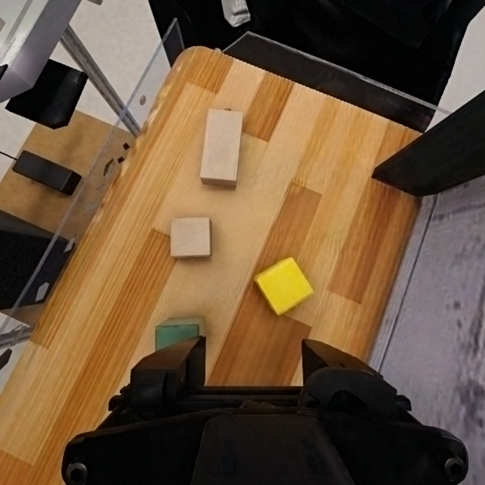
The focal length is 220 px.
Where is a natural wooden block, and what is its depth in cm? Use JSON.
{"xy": [189, 233], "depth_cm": 17.2}
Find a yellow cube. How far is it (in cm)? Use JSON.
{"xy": [281, 279], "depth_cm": 15.4}
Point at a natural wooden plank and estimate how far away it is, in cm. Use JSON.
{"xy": [217, 132], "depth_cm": 18.3}
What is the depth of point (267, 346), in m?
0.177
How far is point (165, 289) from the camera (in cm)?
18.1
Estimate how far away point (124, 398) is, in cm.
7.6
